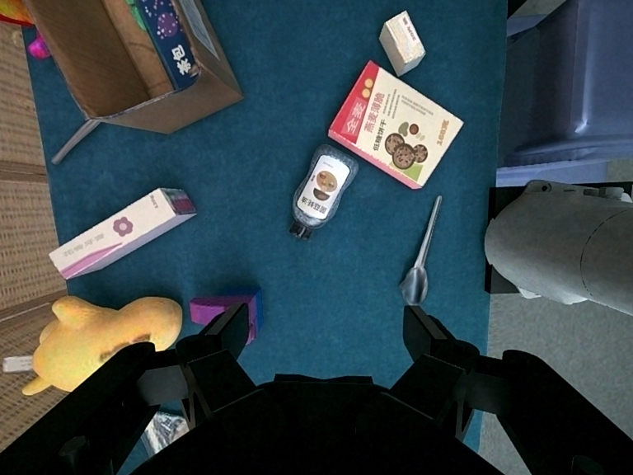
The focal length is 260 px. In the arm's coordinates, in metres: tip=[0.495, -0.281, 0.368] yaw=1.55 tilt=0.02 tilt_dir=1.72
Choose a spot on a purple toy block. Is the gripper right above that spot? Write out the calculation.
Purple toy block: pixel (255, 330)
Going straight down, the gripper lands at: (322, 240)
Offset right in the picture ≈ -0.103 m
Offset up in the picture ≈ -0.132 m
Picture right, in the arm's axes = (cos(yaw), sin(yaw)) = (cos(1.55), sin(1.55)) = (0.021, 1.000)
Picture up, in the arm's axes = (-sin(yaw), cos(yaw)) = (-1.000, 0.021)
Move = offset right × picture right + offset up × picture up = -0.103 × (0.021, 1.000) + (-0.132) × (-1.000, 0.021) = (0.130, -0.106) m
Target = tip + move = (0.495, -0.281) + (0.130, -0.106) = (0.625, -0.387) m
Length of the move = √(0.130² + (-0.106)²) = 0.168 m
Lined up (within 0.02 m)? 0.168 ≥ 0.02, so no
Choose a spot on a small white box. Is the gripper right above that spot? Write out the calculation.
Small white box: pixel (396, 36)
Going straight down, the gripper lands at: (322, 240)
Offset right in the picture ≈ 0.098 m
Offset up in the picture ≈ 0.287 m
Picture right, in the arm's axes = (cos(yaw), sin(yaw)) = (cos(1.55), sin(1.55)) = (0.021, 1.000)
Picture up, in the arm's axes = (-sin(yaw), cos(yaw)) = (-1.000, 0.021)
Move = offset right × picture right + offset up × picture up = 0.098 × (0.021, 1.000) + 0.287 × (-1.000, 0.021) = (-0.285, 0.104) m
Target = tip + move = (0.495, -0.281) + (-0.285, 0.104) = (0.210, -0.177) m
Length of the move = √((-0.285)² + 0.104²) = 0.303 m
Lined up (within 0.02 m)? 0.303 ≥ 0.02, so no
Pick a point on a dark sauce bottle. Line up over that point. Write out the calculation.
Dark sauce bottle: pixel (329, 171)
Going straight down, the gripper lands at: (322, 240)
Offset right in the picture ≈ 0.008 m
Offset up in the picture ≈ 0.107 m
Picture right, in the arm's axes = (cos(yaw), sin(yaw)) = (cos(1.55), sin(1.55)) = (0.021, 1.000)
Picture up, in the arm's axes = (-sin(yaw), cos(yaw)) = (-1.000, 0.021)
Move = offset right × picture right + offset up × picture up = 0.008 × (0.021, 1.000) + 0.107 × (-1.000, 0.021) = (-0.107, 0.010) m
Target = tip + move = (0.495, -0.281) + (-0.107, 0.010) = (0.388, -0.271) m
Length of the move = √((-0.107)² + 0.010²) = 0.107 m
Lined up already (within 0.02 m)? 0.107 ≥ 0.02, so no
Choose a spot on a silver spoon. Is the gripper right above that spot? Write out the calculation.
Silver spoon: pixel (408, 288)
Going straight down, the gripper lands at: (322, 240)
Offset right in the picture ≈ 0.140 m
Offset up in the picture ≈ -0.076 m
Picture right, in the arm's axes = (cos(yaw), sin(yaw)) = (cos(1.55), sin(1.55)) = (0.021, 1.000)
Picture up, in the arm's axes = (-sin(yaw), cos(yaw)) = (-1.000, 0.021)
Move = offset right × picture right + offset up × picture up = 0.140 × (0.021, 1.000) + (-0.076) × (-1.000, 0.021) = (0.079, 0.138) m
Target = tip + move = (0.495, -0.281) + (0.079, 0.138) = (0.574, -0.143) m
Length of the move = √(0.079² + 0.138²) = 0.159 m
Lined up (within 0.02 m)? 0.159 ≥ 0.02, so no
